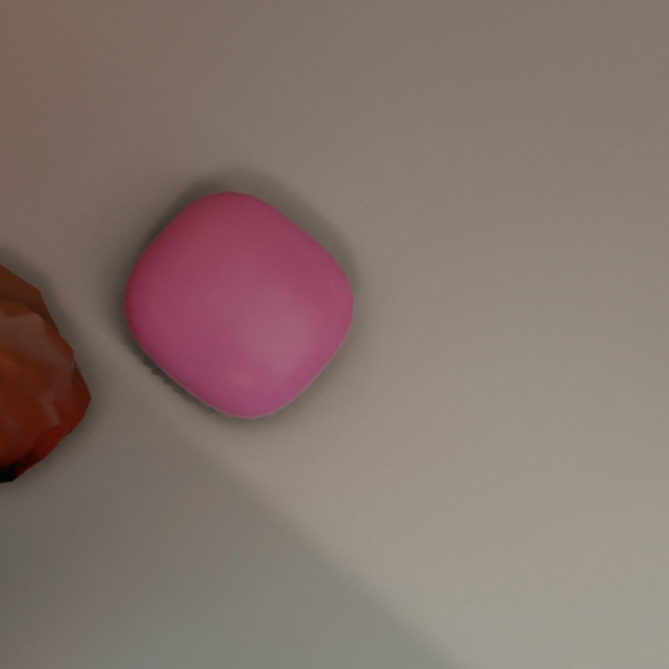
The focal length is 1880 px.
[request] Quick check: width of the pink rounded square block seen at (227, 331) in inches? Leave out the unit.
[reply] 3.1
